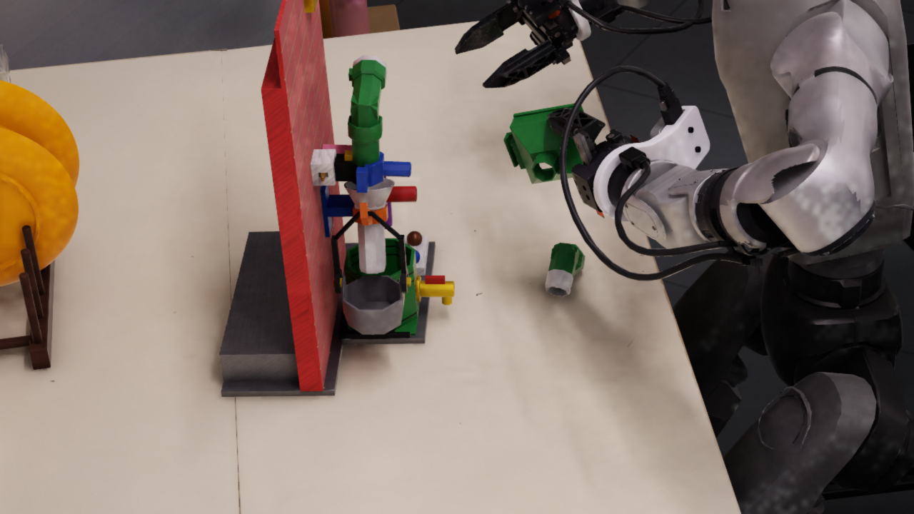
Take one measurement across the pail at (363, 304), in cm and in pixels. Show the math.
Real size ≈ 5.3 cm
Edges: (342, 305), (404, 304)
Size in the image = √((404 - 342)² + (305 - 304)²) = 62 px
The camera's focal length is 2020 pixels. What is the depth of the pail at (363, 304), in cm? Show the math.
Depth = focal length × real size / size in the image = 2020 × 5.3 / 62 = 172.7 cm
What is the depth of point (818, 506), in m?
1.87
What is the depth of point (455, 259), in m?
1.92
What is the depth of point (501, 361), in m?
1.78
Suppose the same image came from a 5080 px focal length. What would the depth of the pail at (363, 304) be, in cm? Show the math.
Depth = focal length × real size / size in the image = 5080 × 5.3 / 62 = 434.3 cm
